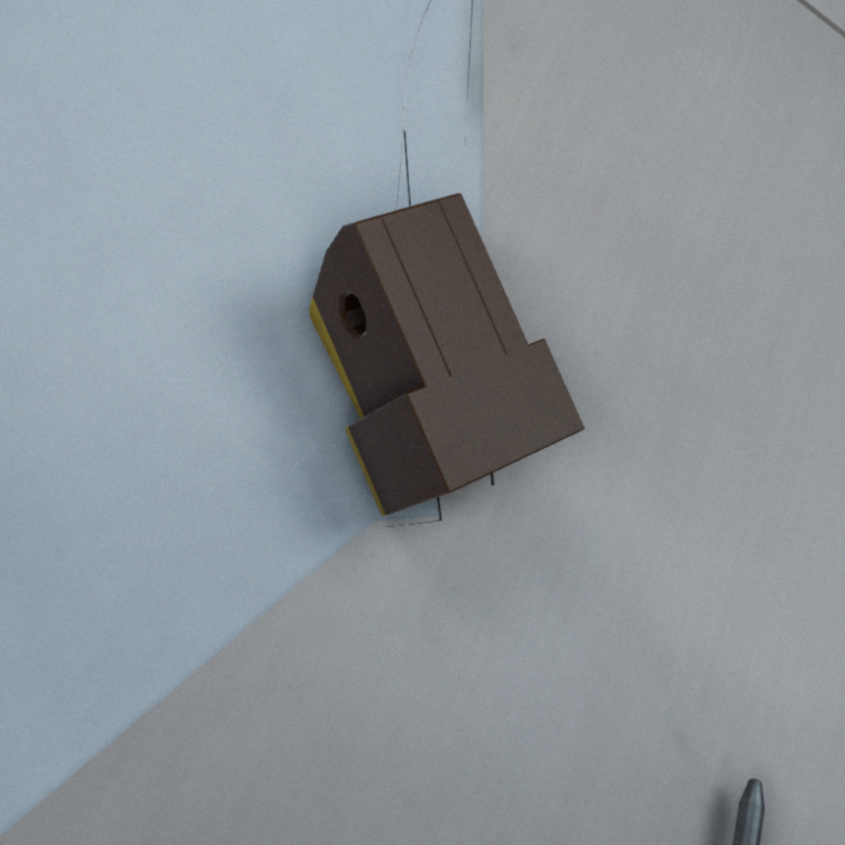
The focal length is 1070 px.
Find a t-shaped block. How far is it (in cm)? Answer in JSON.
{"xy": [417, 326], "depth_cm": 18.6}
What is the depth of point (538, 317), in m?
0.24
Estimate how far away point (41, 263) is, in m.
0.19
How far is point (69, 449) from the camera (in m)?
0.18
